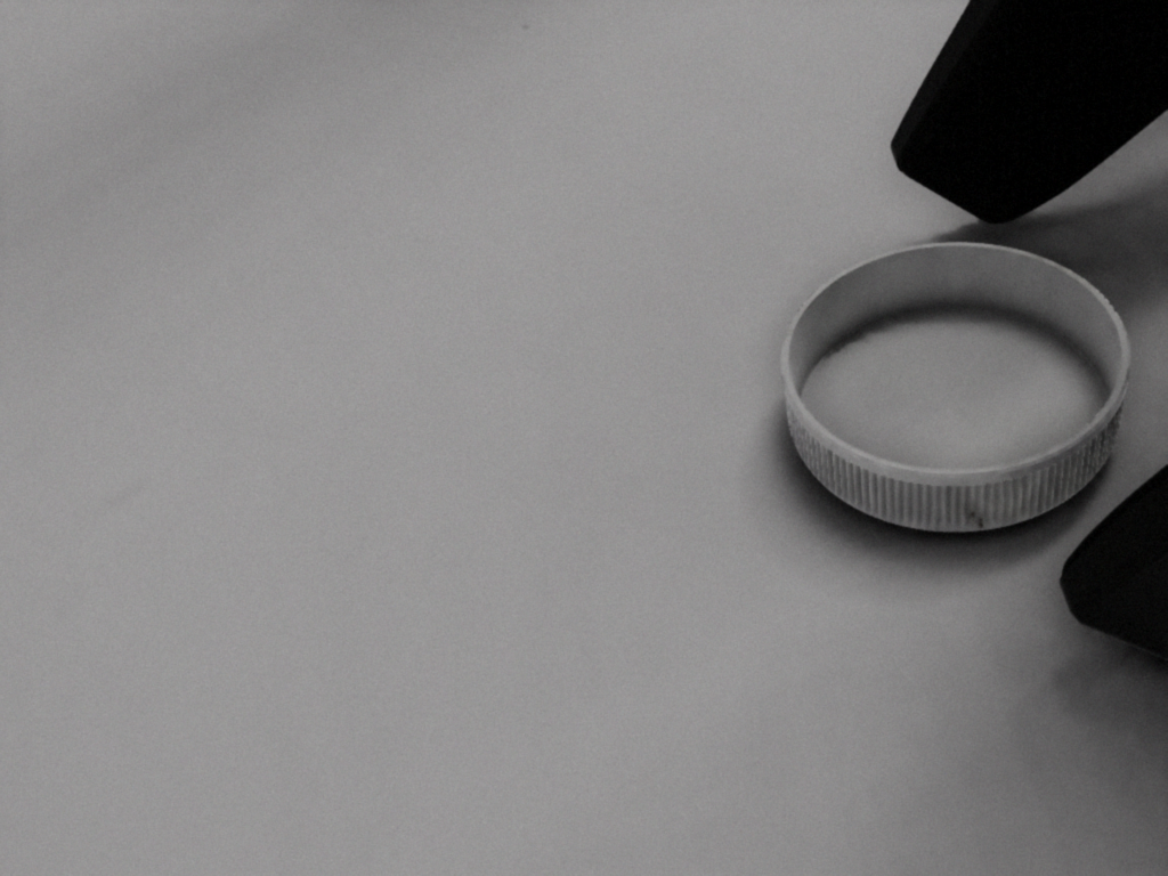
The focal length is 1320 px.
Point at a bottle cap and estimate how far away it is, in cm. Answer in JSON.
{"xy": [988, 357], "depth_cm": 16.7}
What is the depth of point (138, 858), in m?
0.143
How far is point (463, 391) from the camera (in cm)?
18.5
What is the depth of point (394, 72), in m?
0.249
